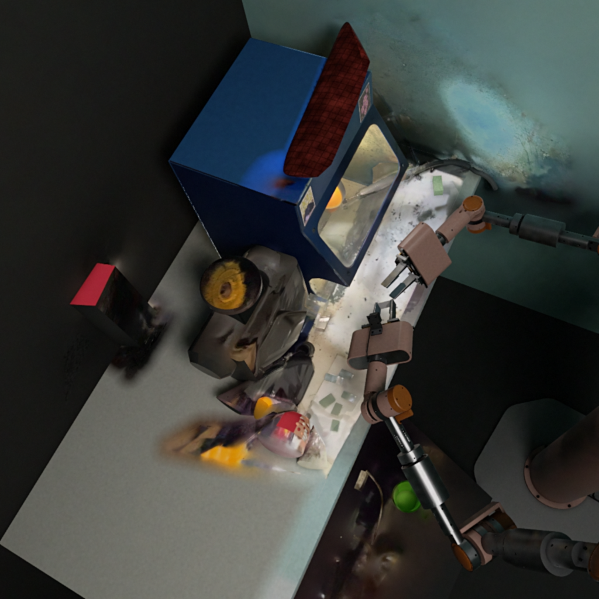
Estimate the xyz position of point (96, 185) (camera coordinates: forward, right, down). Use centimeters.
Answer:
(131.2, -44.3, -24.8)

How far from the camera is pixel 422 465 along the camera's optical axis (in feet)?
3.84

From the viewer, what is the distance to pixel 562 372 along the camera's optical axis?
2179 millimetres

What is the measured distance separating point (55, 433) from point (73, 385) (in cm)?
12.9

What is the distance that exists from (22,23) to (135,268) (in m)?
0.68

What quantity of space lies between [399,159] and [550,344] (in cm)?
110.5

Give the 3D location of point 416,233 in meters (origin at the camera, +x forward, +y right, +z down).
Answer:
(1.413, 0.275, -0.154)

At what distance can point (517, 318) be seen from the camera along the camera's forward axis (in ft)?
7.49

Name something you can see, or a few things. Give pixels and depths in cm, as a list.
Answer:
- packet (290, 441): 141.0 cm
- buffing wheel (220, 283): 131.9 cm
- flexible shaft cable (427, 167): 171.2 cm
- dark red slab (314, 151): 121.8 cm
- large blue box (262, 128): 129.4 cm

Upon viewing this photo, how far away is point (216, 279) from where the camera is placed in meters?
1.32

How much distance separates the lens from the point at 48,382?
1.41 metres

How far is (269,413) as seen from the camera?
144.2 cm

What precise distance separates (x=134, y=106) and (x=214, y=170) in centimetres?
25.3

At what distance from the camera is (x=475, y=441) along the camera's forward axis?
6.956 ft

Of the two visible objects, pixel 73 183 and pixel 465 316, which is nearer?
pixel 73 183

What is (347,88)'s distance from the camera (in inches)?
50.15

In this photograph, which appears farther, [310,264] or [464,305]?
[464,305]
